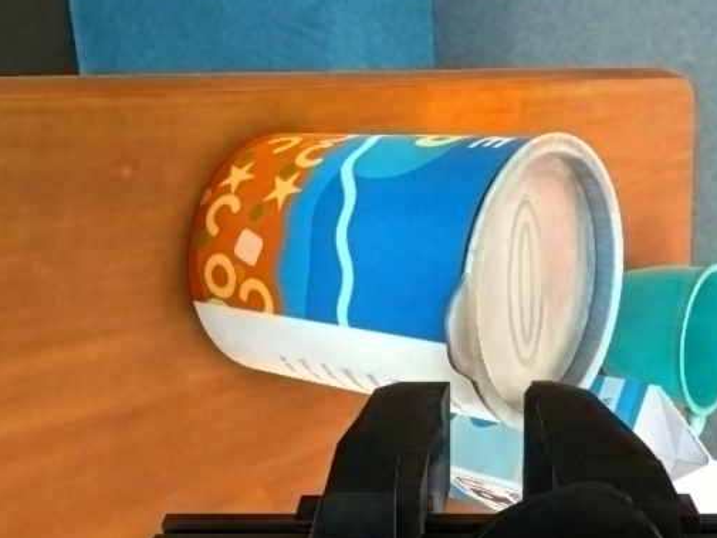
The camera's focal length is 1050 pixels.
In gripper coordinates, how is point (188, 40) offset from the fingertips, in millimeters? Answer in a sentence. -> Your fingertips get to point (188, 40) if you move the hand 127 millimetres to the left, 61 millimetres up and 312 millimetres forward.
how far sideways is point (456, 276) from the tool tip
Give it in millimeters. Answer in a sentence. -> The TCP must translate sideways to align with point (456, 276), by 5 millimetres to the left.
Depth to point (456, 276), please. Give it in millimeters. Answer in a sentence. -> The estimated depth of point (456, 276) from the camera is 203 millimetres.
Along the approach axis only, how far from the fingertips to point (146, 132), in millimeters? Answer in a sentence. -> The remaining forward travel before the fingers are even with point (146, 132) is 57 millimetres.
